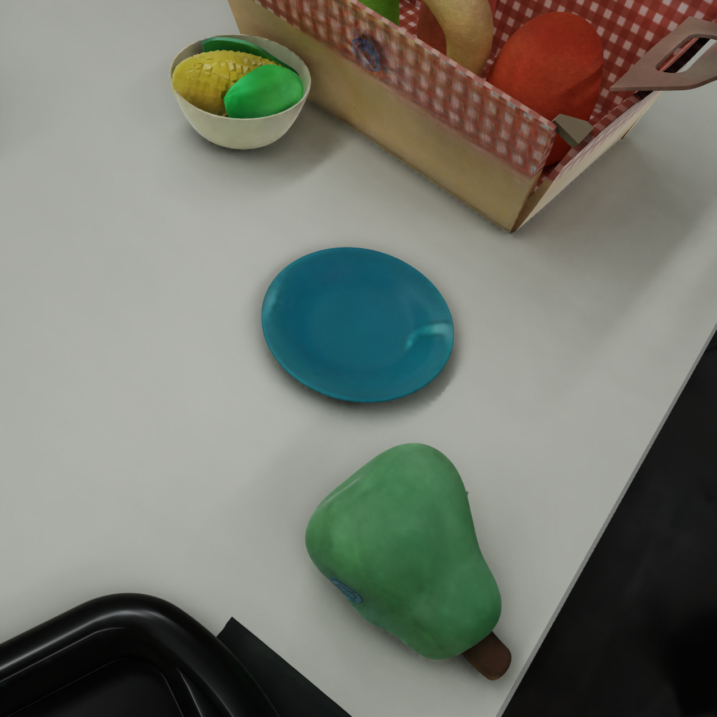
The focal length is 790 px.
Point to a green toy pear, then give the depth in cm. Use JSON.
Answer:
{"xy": [399, 516], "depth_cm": 28.9}

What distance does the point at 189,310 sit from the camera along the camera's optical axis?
40.7 centimetres

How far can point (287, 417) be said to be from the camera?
1.239 ft

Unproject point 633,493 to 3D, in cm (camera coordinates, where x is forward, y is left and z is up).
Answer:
(126.7, -43.9, -21.6)

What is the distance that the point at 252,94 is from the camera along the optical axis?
44.9 centimetres

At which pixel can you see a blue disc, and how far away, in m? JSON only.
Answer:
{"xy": [349, 333], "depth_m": 0.405}

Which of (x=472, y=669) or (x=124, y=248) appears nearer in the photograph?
(x=472, y=669)

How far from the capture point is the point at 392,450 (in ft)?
1.019

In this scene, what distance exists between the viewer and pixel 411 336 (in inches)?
16.09

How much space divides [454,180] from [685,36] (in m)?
0.143

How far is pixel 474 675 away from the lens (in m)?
0.319

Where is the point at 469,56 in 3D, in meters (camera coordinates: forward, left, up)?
(0.462, -0.064, 0.176)

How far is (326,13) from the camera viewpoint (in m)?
0.430

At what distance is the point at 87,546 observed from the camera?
0.329 meters

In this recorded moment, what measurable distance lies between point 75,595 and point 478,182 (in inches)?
11.65

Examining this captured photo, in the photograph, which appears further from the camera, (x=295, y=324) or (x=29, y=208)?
(x=29, y=208)

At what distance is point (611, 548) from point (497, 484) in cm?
92.3

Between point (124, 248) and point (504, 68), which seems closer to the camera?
point (124, 248)

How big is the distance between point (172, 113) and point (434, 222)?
178 mm
